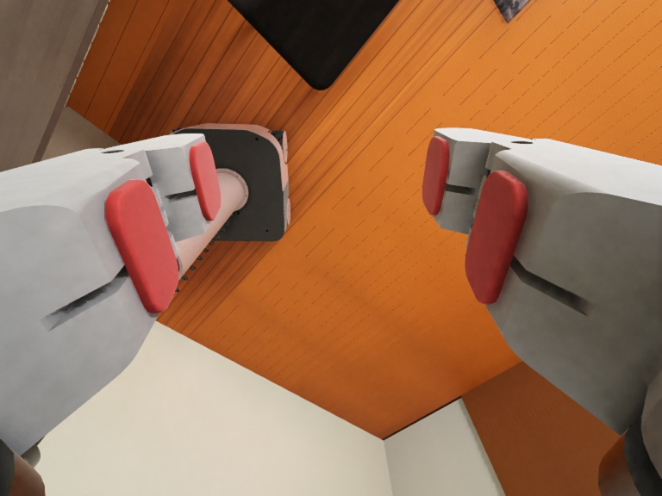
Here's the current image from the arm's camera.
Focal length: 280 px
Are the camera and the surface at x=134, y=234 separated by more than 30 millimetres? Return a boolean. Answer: True
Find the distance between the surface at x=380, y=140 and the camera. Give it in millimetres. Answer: Roughly 1337 millimetres from the viewpoint.
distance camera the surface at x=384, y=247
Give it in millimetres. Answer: Approximately 1623 millimetres.
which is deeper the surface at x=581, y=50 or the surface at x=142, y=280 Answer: The surface at x=581, y=50, by depth.
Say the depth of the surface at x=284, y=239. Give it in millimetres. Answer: That's 1587 millimetres.
